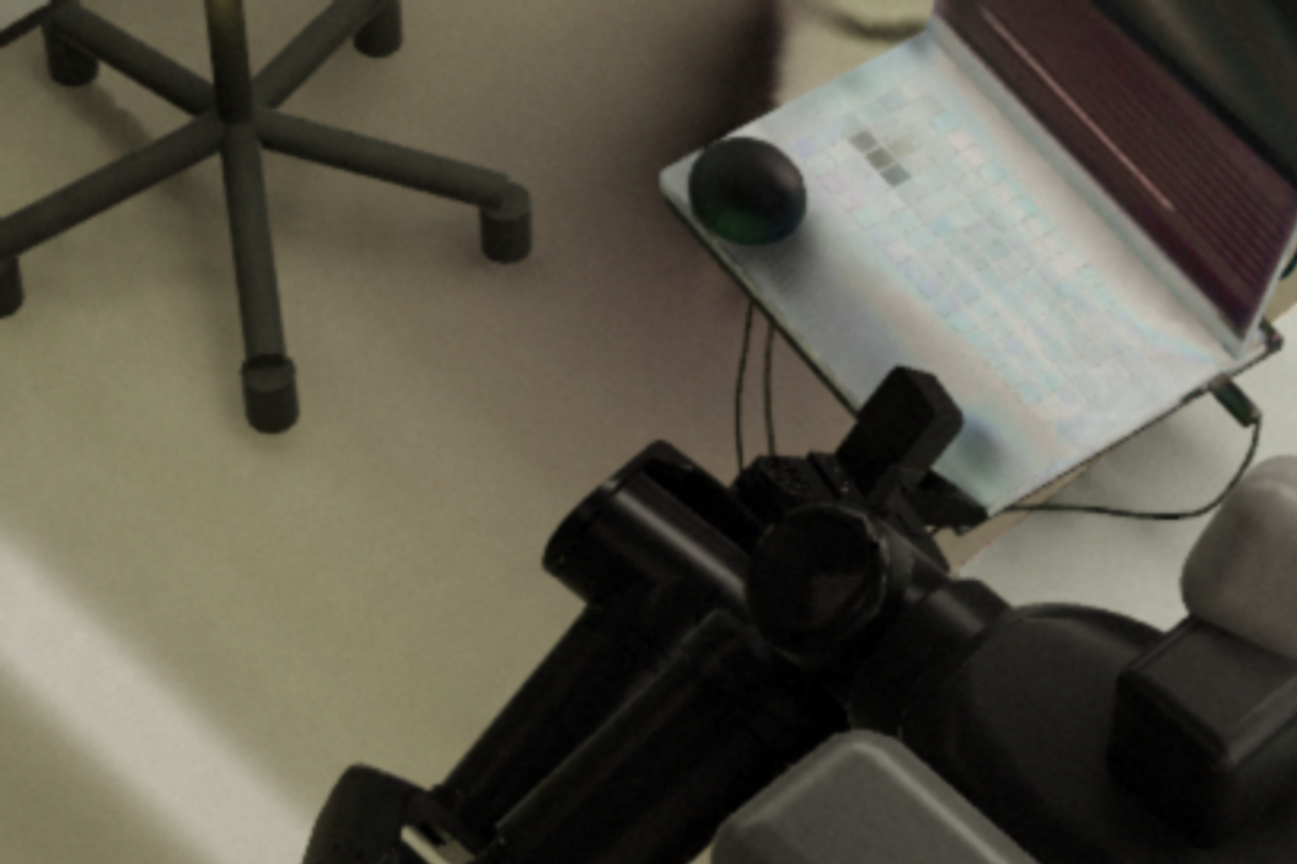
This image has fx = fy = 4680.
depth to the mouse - 10.3 feet.
